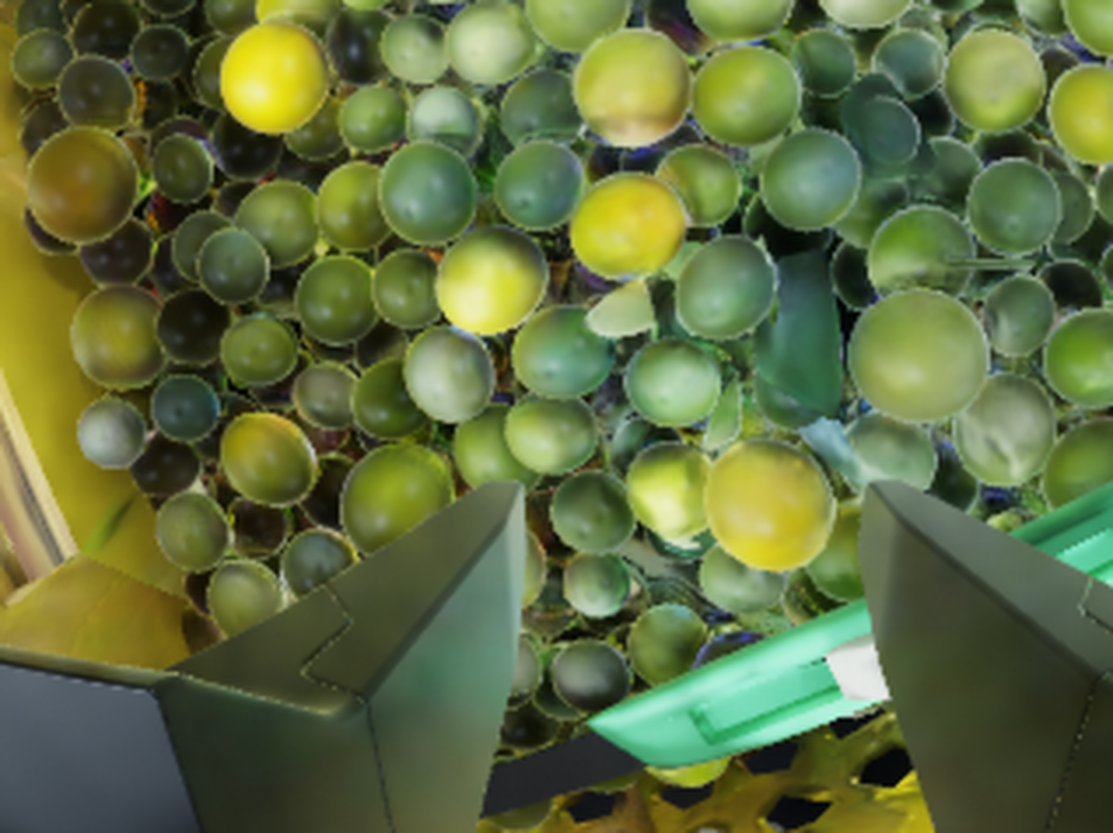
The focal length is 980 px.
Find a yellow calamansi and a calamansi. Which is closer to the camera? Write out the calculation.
Yellow calamansi: at (281, 54), depth ≈ 20.7 cm
Calamansi: at (918, 334), depth ≈ 18.2 cm
Depths: 18.2 < 20.7
Closer: calamansi
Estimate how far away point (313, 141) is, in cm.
22.4
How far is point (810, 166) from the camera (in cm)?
18.9
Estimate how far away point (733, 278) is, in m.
0.186
